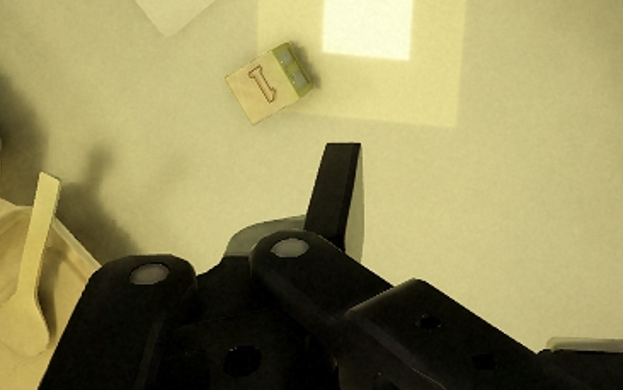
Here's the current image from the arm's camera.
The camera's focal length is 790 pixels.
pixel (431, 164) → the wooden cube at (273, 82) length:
99 mm
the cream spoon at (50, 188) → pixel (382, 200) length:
176 mm
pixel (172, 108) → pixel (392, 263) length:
153 mm
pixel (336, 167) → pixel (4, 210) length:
358 mm
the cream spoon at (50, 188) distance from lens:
439 mm
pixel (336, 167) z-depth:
144 mm
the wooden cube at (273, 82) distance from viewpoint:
411 mm
